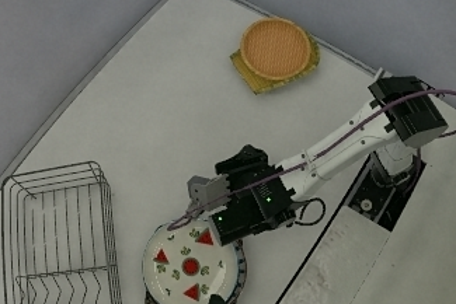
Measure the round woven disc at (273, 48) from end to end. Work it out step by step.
Physical size: about 18.0 cm
Endpoints: (240, 48), (311, 48)
Size in pixels = 311 - 240 = 71 px
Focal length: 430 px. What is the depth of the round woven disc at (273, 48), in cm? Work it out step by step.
Distance from the camera = focal length * physical size / size in pixels = 430 * 18.0 / 71 = 109.0 cm
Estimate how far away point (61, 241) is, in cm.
92.7
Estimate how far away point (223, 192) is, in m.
0.778
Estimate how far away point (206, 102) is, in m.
1.048
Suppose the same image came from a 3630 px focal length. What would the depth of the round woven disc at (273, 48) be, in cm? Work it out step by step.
Distance from the camera = focal length * physical size / size in pixels = 3630 * 18.0 / 71 = 920.3 cm
